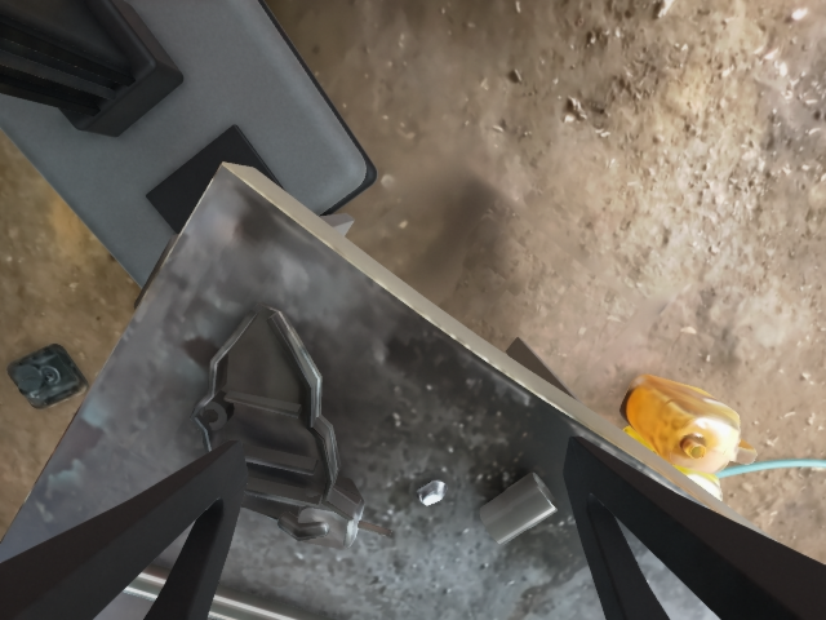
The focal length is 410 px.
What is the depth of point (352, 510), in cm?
20.7
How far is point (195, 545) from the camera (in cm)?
9.5
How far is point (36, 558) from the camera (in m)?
0.061
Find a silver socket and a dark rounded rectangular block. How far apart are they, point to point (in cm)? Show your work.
Silver socket: at (496, 514), depth: about 22.8 cm
Dark rounded rectangular block: at (48, 377), depth: about 97.3 cm
Gap across the image: about 90.4 cm
Depth gap = 97.3 - 22.8 = 74.5 cm
Straight-line distance = sqrt(gap across the image^2 + depth gap^2) = sqrt(90.4^2 + 74.5^2) = 117.1 cm
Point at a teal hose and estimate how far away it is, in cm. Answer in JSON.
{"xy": [760, 465], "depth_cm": 106.3}
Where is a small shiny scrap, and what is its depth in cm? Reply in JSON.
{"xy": [423, 496], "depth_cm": 23.5}
